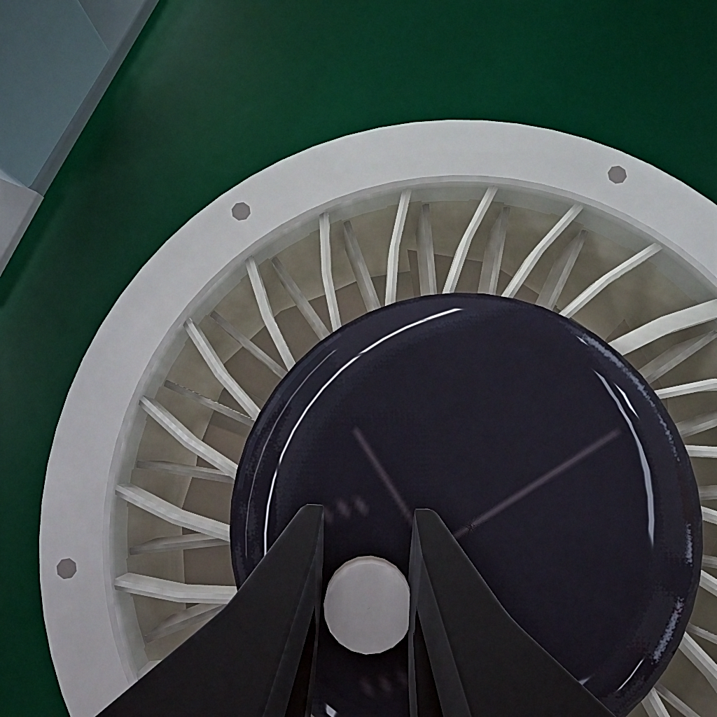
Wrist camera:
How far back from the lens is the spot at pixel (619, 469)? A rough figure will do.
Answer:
0.12 metres
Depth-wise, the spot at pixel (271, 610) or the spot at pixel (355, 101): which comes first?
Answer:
The spot at pixel (271, 610)
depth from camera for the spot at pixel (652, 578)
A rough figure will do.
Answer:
0.12 metres
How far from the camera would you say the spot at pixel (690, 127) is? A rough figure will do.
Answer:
0.20 metres
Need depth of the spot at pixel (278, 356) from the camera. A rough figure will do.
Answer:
0.17 metres
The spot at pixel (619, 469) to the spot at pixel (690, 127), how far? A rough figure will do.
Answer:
0.12 metres
